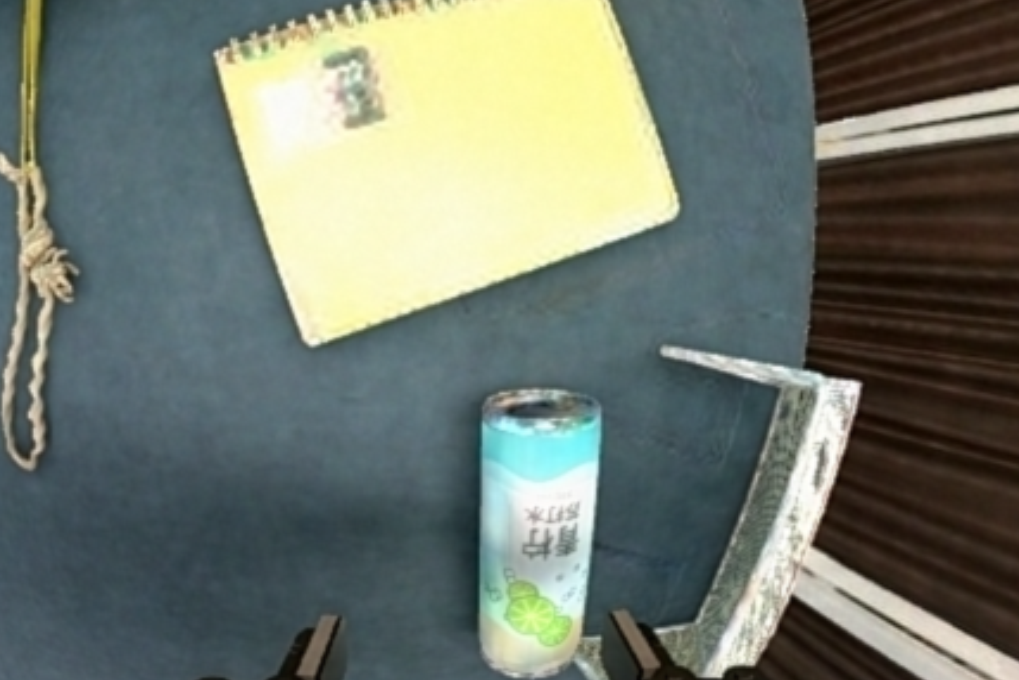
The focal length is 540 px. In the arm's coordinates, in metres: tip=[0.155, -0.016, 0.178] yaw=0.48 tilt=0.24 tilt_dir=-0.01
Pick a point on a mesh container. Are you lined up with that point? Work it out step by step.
Mesh container: at (804, 479)
Spot straight below the gripper: (423, 502)
Error right in the picture: about 0.142 m
Error up in the picture: about 0.035 m
Picture right, in the arm's axes = (cos(yaw), sin(yaw)) = (cos(0.48), sin(0.48)) = (0.887, 0.462)
Picture up, in the arm's axes = (-sin(yaw), cos(yaw)) = (-0.462, 0.887)
Move = error right * picture right + error up * picture up = 0.142 * (0.887, 0.462) + 0.035 * (-0.462, 0.887) = (0.110, 0.097) m
Target = tip + move = (0.155, -0.016) + (0.110, 0.097) = (0.265, 0.081) m
Distance to move = sqrt(0.110^2 + 0.097^2) = 0.147 m
Lined up (within 0.02 m)? 0.147 >= 0.02, so no
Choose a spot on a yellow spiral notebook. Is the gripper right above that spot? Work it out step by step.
Yellow spiral notebook: at (547, 110)
Spot straight below the gripper: (423, 502)
Error right in the picture: about 0.061 m
Error up in the picture: about 0.198 m
Picture right, in the arm's axes = (cos(yaw), sin(yaw)) = (cos(0.48), sin(0.48)) = (0.887, 0.462)
Picture up, in the arm's axes = (-sin(yaw), cos(yaw)) = (-0.462, 0.887)
Move = error right * picture right + error up * picture up = 0.061 * (0.887, 0.462) + 0.198 * (-0.462, 0.887) = (-0.037, 0.204) m
Target = tip + move = (0.155, -0.016) + (-0.037, 0.204) = (0.118, 0.188) m
Distance to move = sqrt((-0.037)^2 + 0.204^2) = 0.207 m
Lined up (within 0.02 m)? 0.207 >= 0.02, so no
